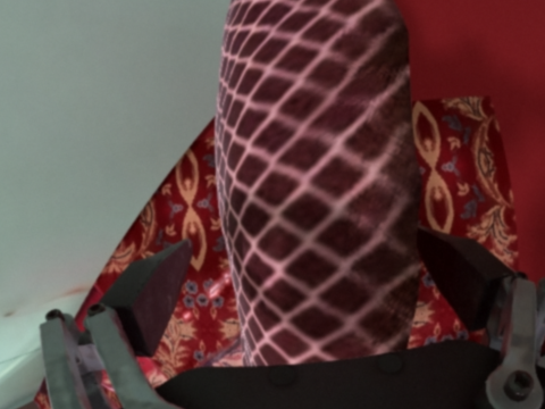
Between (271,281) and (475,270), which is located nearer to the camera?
(475,270)

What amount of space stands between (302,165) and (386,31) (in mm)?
53

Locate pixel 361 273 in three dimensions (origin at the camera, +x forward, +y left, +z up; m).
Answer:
(0.080, -0.025, -0.019)

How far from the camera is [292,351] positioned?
0.302 ft

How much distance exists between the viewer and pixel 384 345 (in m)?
0.075

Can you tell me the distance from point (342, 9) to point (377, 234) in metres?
0.076

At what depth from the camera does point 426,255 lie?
109mm

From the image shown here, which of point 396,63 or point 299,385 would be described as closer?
point 299,385

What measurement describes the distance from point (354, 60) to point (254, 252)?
73 millimetres

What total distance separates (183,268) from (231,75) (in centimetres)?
8.6

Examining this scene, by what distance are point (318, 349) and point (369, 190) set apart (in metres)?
0.052

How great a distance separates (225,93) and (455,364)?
0.133m

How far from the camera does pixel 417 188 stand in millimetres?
73

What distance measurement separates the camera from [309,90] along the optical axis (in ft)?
0.298

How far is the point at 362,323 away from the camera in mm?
78

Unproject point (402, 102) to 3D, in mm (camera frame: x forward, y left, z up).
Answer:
(75, -37, 29)

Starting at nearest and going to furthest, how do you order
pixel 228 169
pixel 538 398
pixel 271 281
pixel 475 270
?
pixel 538 398 → pixel 475 270 → pixel 271 281 → pixel 228 169

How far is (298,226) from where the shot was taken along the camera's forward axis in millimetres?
90

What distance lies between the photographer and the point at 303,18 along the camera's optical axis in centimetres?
9.3

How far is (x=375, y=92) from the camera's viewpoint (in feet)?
0.259

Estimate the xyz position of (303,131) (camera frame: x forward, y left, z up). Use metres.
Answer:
(0.091, -0.010, 0.023)

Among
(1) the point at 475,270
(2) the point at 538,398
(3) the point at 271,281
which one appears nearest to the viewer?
(2) the point at 538,398
